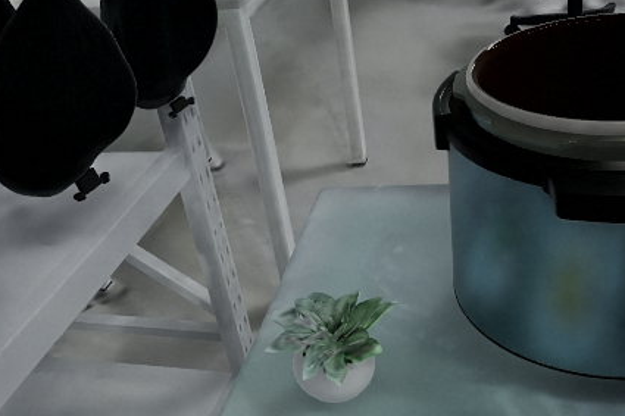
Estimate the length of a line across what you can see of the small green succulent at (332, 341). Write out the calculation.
Real span: about 8.9 cm
Endpoints: (270, 320), (374, 356)
Span in the image = sqrt((374 - 270)^2 + (356 - 320)^2) = 110 px
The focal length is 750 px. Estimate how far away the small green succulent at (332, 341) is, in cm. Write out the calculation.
Distance from the camera = focal length * real span / span in the image = 750 * 8.9 / 110 = 60.7 cm
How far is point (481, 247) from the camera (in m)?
0.565
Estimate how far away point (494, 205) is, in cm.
52.9
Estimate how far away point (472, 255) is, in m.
0.582
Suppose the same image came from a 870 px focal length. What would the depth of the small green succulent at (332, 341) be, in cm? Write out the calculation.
Distance from the camera = focal length * real span / span in the image = 870 * 8.9 / 110 = 70.4 cm
